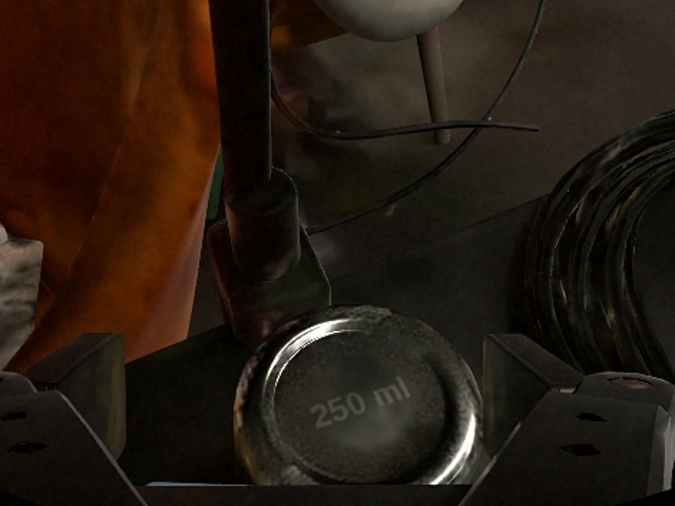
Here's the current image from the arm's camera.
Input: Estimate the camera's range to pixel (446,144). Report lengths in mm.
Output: 1418 millimetres.
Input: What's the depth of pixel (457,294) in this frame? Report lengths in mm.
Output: 268 millimetres.
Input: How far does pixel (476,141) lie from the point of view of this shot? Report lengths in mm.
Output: 1424 millimetres.
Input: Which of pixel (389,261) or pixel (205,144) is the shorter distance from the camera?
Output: Pixel (389,261).
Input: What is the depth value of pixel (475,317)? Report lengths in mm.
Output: 262 millimetres.
